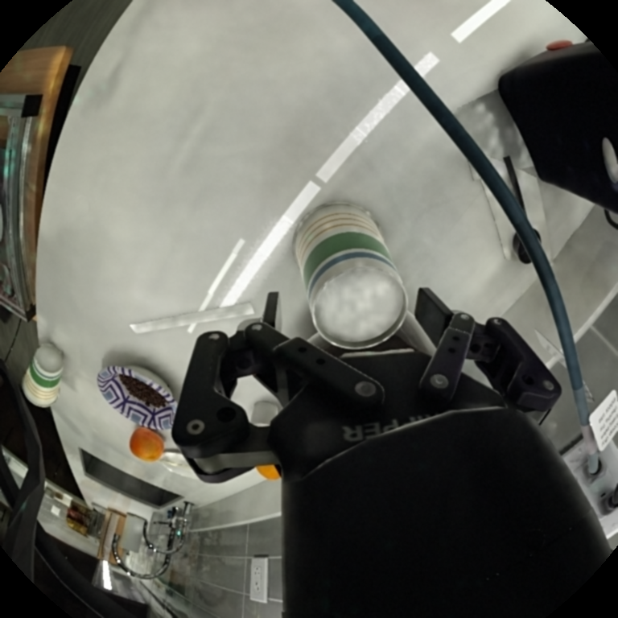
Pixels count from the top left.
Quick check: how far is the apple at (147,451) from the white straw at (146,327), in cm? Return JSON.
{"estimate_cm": 28.8}
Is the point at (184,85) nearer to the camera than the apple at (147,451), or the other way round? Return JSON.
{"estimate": "point at (184,85)"}
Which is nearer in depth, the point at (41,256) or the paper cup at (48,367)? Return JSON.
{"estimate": "point at (41,256)"}
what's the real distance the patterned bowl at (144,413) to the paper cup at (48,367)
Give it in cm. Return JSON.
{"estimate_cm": 19.6}
